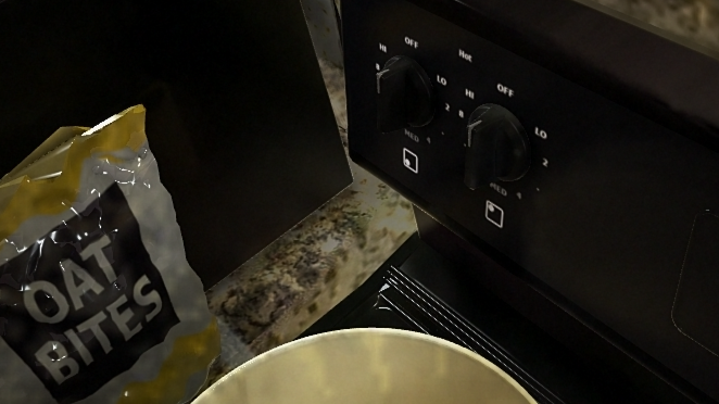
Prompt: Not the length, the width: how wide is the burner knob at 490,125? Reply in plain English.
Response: My estimate is 33 millimetres.

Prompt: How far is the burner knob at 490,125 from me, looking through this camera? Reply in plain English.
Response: Around 443 millimetres.

